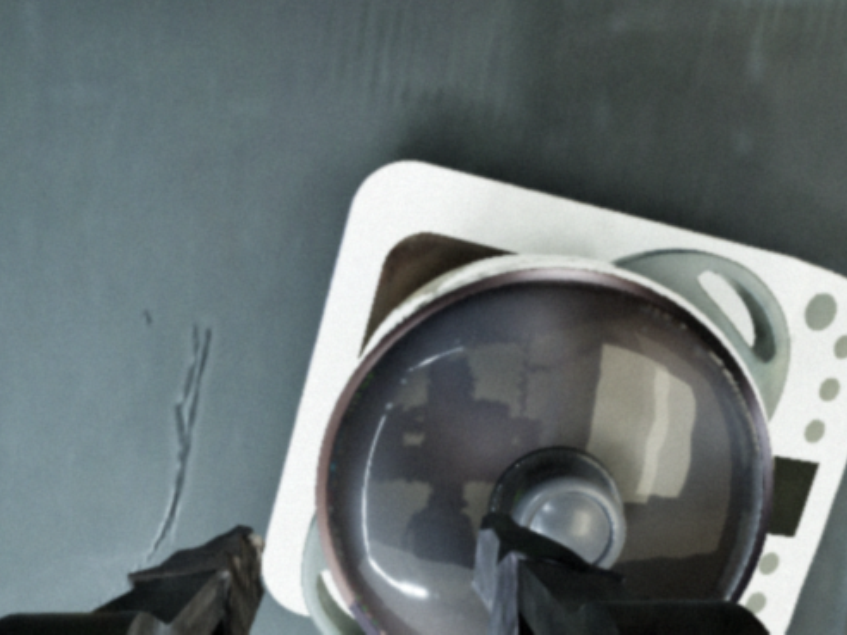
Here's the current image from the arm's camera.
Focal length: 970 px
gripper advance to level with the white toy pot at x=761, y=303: 7.2cm.
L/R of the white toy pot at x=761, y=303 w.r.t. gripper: Right.
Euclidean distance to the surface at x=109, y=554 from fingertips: 19.5cm.
